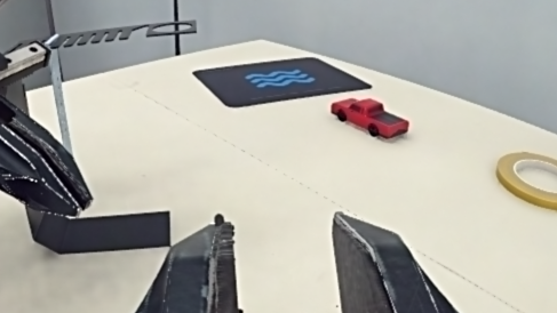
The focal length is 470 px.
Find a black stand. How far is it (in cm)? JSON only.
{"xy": [153, 227], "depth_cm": 40.8}
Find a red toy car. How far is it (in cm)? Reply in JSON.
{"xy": [387, 122], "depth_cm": 54.9}
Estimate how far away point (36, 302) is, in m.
0.327
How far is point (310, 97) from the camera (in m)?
0.698
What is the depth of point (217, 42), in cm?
137.2
